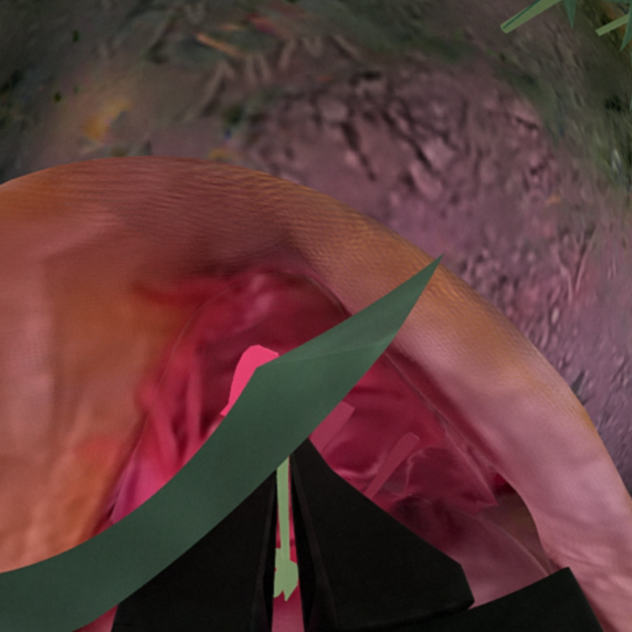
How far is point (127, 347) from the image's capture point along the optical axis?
12.6 centimetres

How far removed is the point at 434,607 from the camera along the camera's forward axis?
1.21 inches

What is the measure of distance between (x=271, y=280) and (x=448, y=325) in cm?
10.4

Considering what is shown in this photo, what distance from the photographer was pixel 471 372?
0.308 feet

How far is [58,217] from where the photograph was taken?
0.225ft

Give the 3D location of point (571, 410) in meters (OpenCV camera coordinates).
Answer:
(0.070, 0.026, 0.072)

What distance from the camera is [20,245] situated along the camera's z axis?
0.063 meters

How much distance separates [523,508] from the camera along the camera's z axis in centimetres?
17.7

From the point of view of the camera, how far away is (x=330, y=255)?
115 millimetres

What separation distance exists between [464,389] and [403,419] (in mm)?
67

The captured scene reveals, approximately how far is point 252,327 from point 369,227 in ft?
0.303

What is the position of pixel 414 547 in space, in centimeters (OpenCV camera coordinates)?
(1.6, 3.5, 4.3)

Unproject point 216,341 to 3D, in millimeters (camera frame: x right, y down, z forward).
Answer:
(-50, 13, 164)

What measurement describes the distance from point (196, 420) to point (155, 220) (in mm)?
86

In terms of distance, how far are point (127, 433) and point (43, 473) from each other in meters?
0.047

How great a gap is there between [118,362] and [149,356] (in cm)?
2.0

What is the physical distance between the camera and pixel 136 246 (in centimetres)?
10.8

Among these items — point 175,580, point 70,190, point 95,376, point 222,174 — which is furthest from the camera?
point 95,376

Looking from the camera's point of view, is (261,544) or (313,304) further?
(313,304)

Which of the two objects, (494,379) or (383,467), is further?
(383,467)

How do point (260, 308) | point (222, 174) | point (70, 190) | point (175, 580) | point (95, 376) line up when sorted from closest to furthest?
point (175, 580)
point (70, 190)
point (222, 174)
point (95, 376)
point (260, 308)

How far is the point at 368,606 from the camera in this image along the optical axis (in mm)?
32
